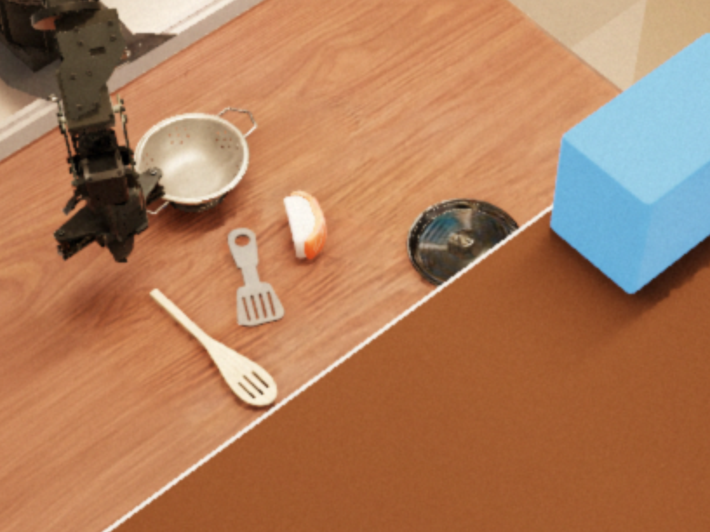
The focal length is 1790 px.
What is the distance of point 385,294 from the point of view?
1.468 metres

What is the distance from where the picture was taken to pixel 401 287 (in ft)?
4.831

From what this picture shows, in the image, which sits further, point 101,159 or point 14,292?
point 14,292

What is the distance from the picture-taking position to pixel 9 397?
141.3cm

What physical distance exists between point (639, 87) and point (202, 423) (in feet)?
1.386

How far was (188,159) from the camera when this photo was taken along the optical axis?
5.052 ft

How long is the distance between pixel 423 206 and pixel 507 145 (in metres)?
0.100

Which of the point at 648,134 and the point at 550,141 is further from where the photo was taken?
the point at 550,141

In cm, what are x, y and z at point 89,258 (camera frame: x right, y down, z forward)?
(-22.0, -0.7, 149.3)

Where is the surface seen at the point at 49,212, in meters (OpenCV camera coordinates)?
(-0.259, -0.045, 1.522)

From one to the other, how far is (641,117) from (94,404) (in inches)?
18.80

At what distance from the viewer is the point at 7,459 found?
1.379m

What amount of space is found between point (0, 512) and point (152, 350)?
17.8 cm

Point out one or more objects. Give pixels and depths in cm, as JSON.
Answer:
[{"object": "blue box", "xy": [632, 167], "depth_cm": 127.7}, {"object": "gray slotted spatula", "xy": [247, 252], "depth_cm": 149.0}, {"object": "wooden slotted spatula", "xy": [241, 369], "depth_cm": 142.0}, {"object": "silver colander", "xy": [194, 176], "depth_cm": 153.1}]

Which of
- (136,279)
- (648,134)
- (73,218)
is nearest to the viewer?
(648,134)

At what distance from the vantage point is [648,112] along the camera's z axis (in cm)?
130.8

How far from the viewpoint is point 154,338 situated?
1445mm

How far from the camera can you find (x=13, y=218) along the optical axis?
1.519m
